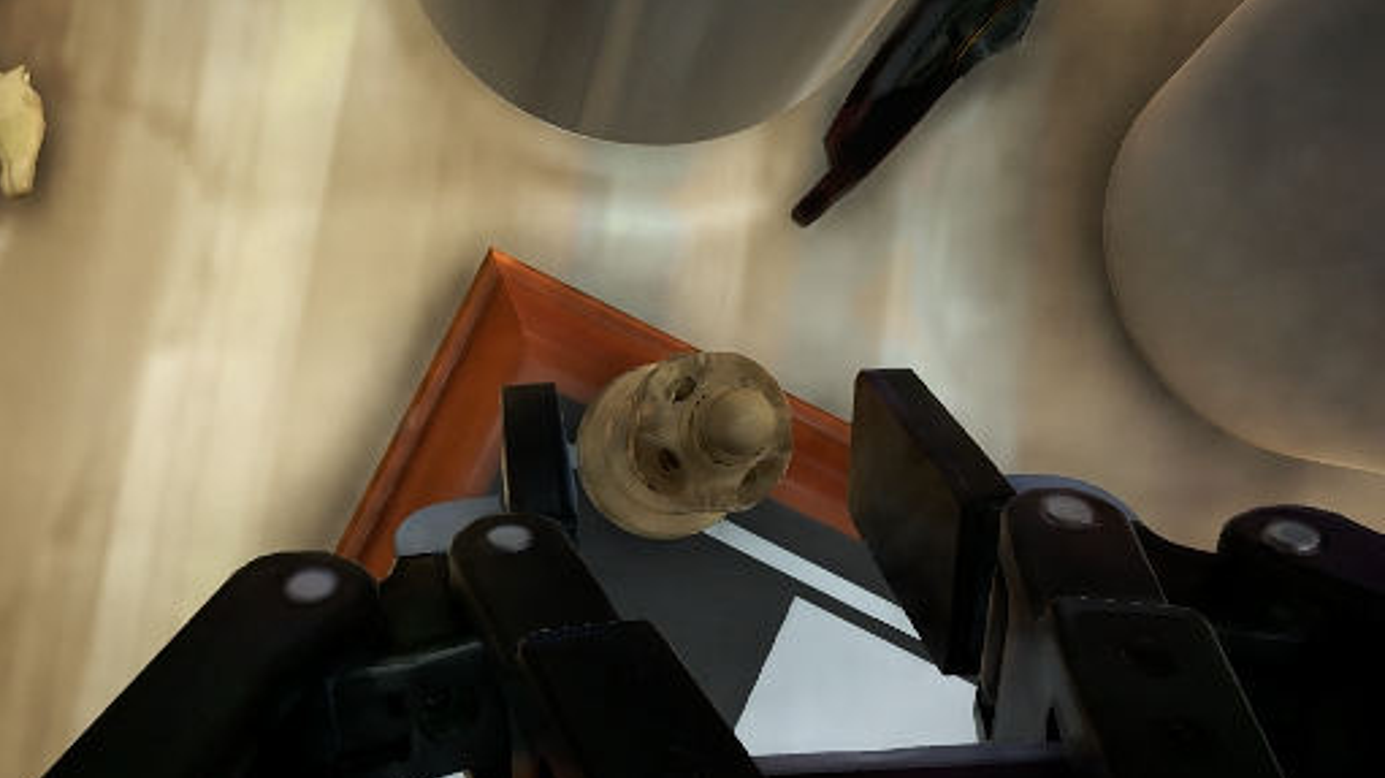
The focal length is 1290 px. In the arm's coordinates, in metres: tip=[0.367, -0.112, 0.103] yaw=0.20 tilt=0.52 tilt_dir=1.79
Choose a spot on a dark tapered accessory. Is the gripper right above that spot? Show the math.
Dark tapered accessory: at (887, 101)
Where the gripper would land: (693, 439)
Offset right in the picture: about 0.048 m
Offset up in the picture: about 0.063 m
Picture right, in the arm's axes = (cos(yaw), sin(yaw)) = (cos(0.20), sin(0.20)) = (0.980, 0.199)
Picture up, in the arm's axes = (-sin(yaw), cos(yaw)) = (-0.199, 0.980)
Move = offset right * picture right + offset up * picture up = 0.048 * (0.980, 0.199) + 0.063 * (-0.199, 0.980) = (0.035, 0.071) m
Target = tip + move = (0.367, -0.112) + (0.035, 0.071) = (0.402, -0.041) m
Distance to move = sqrt(0.035^2 + 0.071^2) = 0.079 m
Lined up (within 0.02 m)? 0.079 >= 0.02, so no
